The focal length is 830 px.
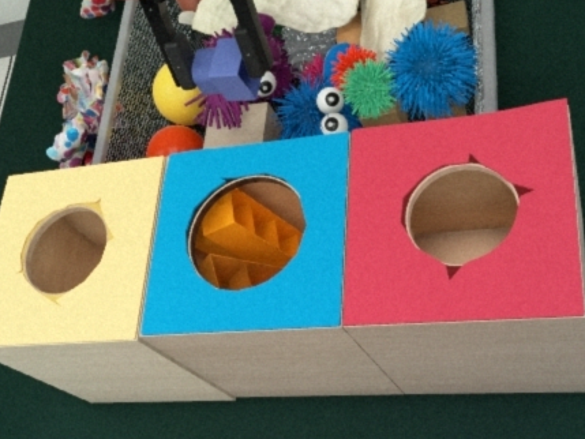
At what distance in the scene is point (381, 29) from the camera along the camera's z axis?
2.111 feet

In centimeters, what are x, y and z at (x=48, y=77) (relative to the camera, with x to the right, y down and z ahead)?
(-25.3, -14.8, 85.7)

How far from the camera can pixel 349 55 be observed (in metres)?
0.64

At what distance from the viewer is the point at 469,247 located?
606 millimetres

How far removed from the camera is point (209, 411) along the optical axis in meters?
0.63

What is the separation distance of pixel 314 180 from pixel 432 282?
10.2 centimetres

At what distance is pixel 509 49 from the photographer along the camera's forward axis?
676 millimetres

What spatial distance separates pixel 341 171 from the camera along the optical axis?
1.640 ft

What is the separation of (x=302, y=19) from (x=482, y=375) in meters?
0.34

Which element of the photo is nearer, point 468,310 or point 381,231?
point 468,310

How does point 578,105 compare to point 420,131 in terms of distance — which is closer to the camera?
point 420,131

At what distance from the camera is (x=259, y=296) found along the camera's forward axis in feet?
1.58

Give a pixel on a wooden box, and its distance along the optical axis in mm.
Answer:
(467, 226), 607 mm

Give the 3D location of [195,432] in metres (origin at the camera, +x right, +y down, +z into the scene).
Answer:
(-0.073, 0.161, 0.627)

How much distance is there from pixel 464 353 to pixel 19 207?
0.32m

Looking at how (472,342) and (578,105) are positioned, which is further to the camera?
(578,105)

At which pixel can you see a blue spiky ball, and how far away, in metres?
(443, 71), 0.599 metres

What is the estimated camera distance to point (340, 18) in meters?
0.67

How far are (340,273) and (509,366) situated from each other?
0.404ft
